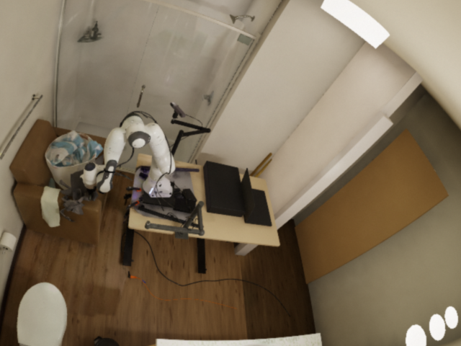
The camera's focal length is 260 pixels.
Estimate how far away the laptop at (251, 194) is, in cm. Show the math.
Real size ≈ 46.9 cm
Edges: (246, 168), (258, 224)
Size in the image = √((258 - 246)² + (224 - 168)²) = 57 px
Distance = focal length × real size / size in the image = 260 × 46.9 / 57 = 213.9 cm
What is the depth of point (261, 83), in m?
1.906
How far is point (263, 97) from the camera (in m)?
2.015
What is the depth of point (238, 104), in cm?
207.5
